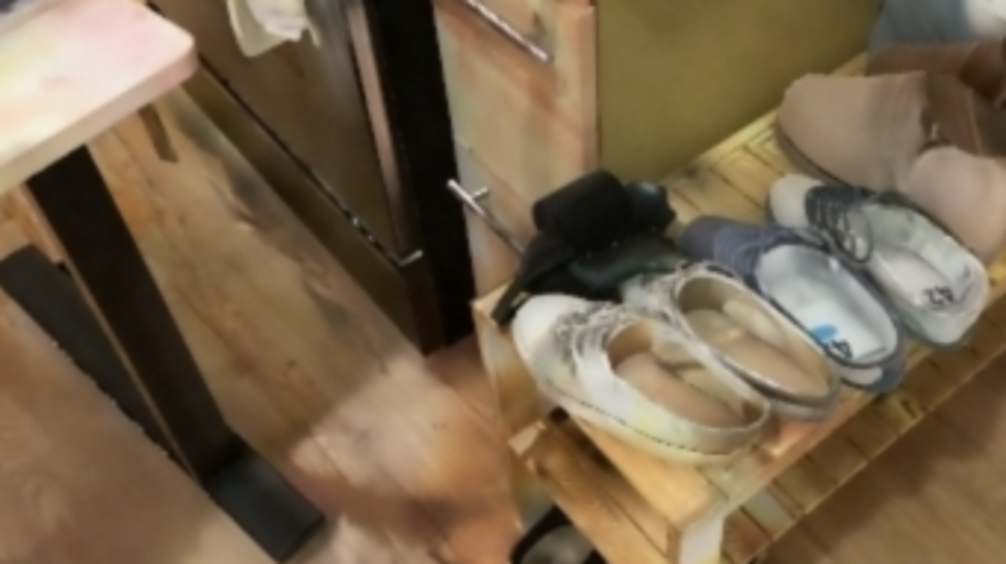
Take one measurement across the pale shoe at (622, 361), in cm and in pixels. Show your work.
Physical span ≈ 22.3 cm
Edge pixels: (522, 307), (758, 436)
Apparent span = √((758 − 522)² + (436 − 307)²) = 269 px
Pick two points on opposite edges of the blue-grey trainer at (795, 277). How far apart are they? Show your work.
Physical span ≈ 20.3 cm
Edge pixels: (721, 215), (905, 370)
Apparent span = √((905 − 721)² + (370 − 215)²) = 241 px
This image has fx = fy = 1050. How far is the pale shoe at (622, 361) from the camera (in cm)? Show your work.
Depth = focal length × physical span ÷ apparent span = 1050 × 22.3 ÷ 269 = 87.0 cm
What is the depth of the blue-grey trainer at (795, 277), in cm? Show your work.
Depth = focal length × physical span ÷ apparent span = 1050 × 20.3 ÷ 241 = 88.4 cm
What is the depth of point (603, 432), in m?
0.849
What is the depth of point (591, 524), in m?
1.042
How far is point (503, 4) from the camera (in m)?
0.917
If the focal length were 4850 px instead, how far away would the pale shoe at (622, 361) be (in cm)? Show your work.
Depth = focal length × physical span ÷ apparent span = 4850 × 22.3 ÷ 269 = 402.1 cm
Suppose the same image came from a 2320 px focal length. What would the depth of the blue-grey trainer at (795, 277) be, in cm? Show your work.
Depth = focal length × physical span ÷ apparent span = 2320 × 20.3 ÷ 241 = 195.4 cm
